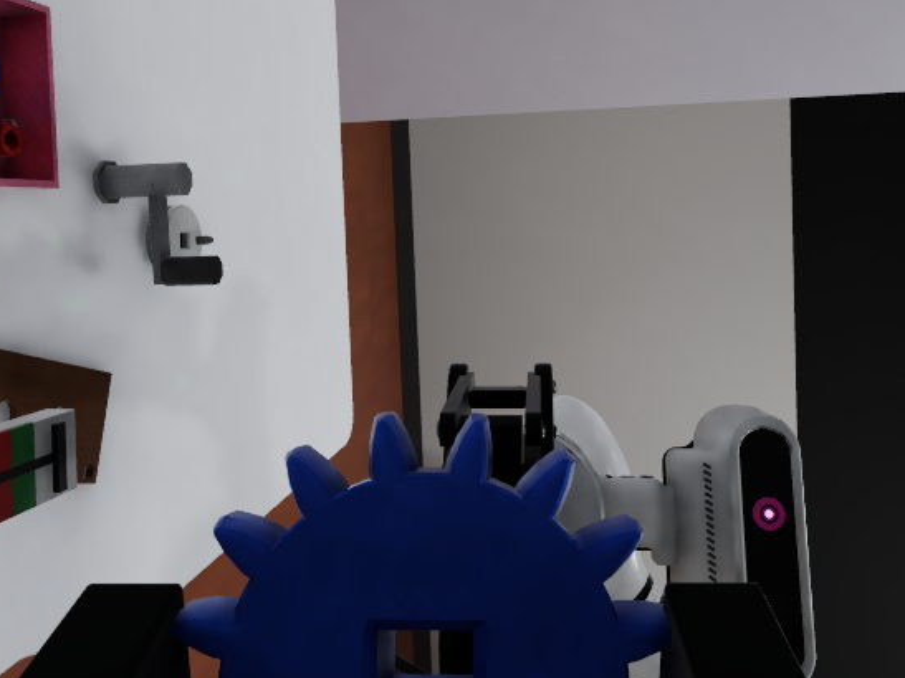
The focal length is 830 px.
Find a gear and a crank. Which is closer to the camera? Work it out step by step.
Gear: pixel (435, 541), depth ≈ 7.7 cm
Crank: pixel (119, 181), depth ≈ 40.2 cm
Comparison: 7.7 < 40.2
Answer: gear
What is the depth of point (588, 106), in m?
1.67
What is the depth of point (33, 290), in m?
0.36
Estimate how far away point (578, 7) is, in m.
1.41
